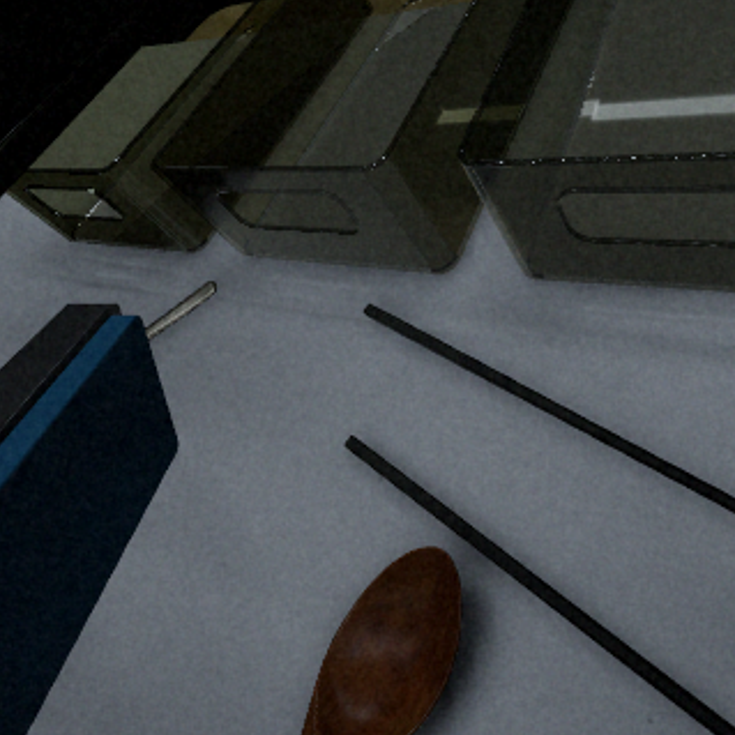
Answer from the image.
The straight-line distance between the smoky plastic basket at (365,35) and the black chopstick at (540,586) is 384 mm.
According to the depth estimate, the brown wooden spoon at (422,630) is 235 mm from the camera.
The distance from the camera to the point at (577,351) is 254 mm.
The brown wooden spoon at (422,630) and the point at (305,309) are 170 mm apart.
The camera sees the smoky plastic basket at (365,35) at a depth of 439 mm.
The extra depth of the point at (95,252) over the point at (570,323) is 222 mm.
